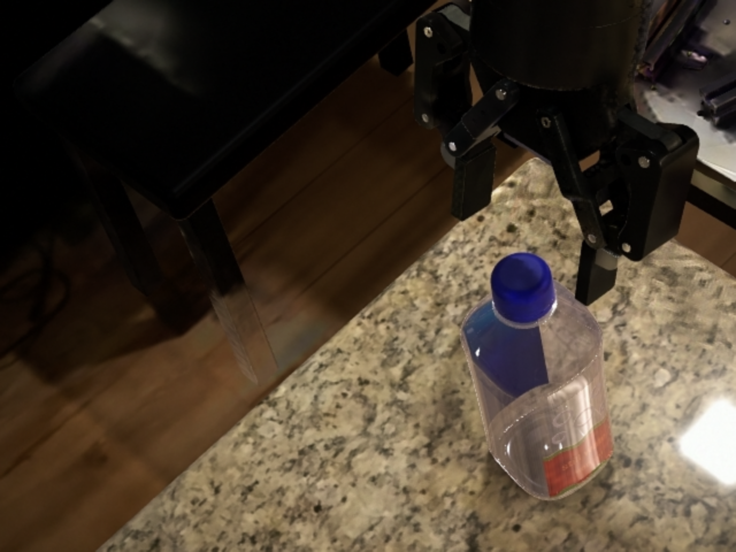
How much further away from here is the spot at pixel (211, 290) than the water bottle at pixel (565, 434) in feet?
3.2
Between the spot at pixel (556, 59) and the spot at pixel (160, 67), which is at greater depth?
spot at pixel (160, 67)
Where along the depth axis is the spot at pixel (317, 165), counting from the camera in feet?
7.2
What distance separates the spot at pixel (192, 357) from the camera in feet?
6.7
